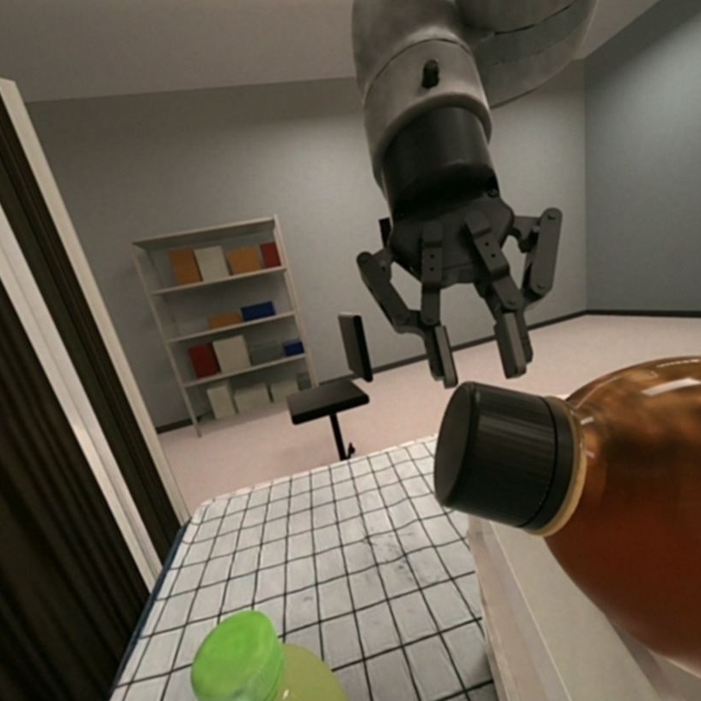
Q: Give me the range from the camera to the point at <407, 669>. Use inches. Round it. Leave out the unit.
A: 10
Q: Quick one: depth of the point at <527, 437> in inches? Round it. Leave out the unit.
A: 2
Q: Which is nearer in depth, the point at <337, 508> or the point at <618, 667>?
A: point at <618, 667>
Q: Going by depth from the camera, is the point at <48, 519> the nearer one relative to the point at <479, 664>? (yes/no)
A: no
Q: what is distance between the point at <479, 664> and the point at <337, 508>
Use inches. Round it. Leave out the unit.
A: 11
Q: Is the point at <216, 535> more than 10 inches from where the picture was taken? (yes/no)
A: yes
